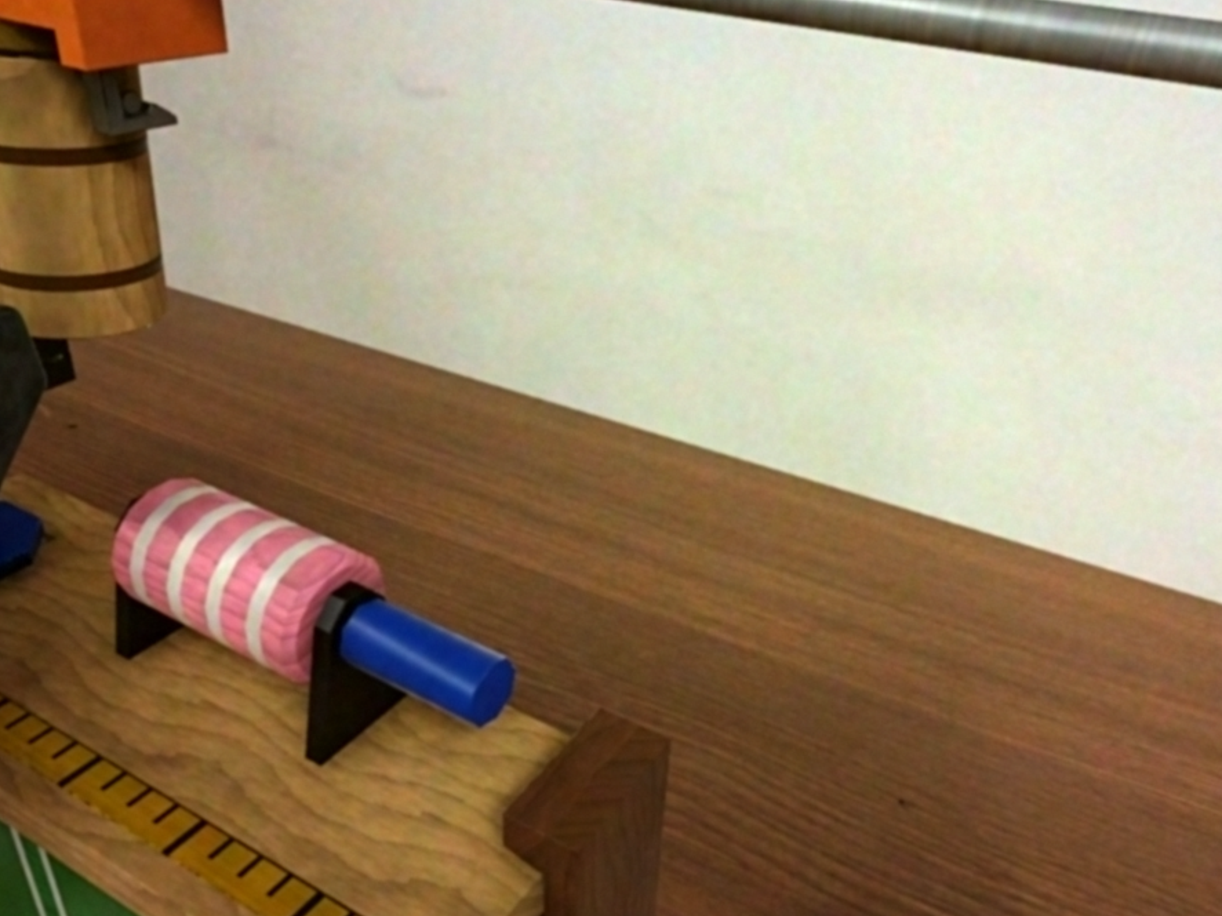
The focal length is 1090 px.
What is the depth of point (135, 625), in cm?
25.9
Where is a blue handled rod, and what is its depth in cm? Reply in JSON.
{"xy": [384, 651], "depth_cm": 22.1}
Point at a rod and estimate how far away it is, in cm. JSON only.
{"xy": [1156, 43], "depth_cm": 10.5}
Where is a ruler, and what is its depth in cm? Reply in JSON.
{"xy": [91, 780], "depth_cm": 22.8}
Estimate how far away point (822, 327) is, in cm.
54.2
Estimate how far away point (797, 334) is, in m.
0.549
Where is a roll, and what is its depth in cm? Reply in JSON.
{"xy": [202, 535], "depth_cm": 23.6}
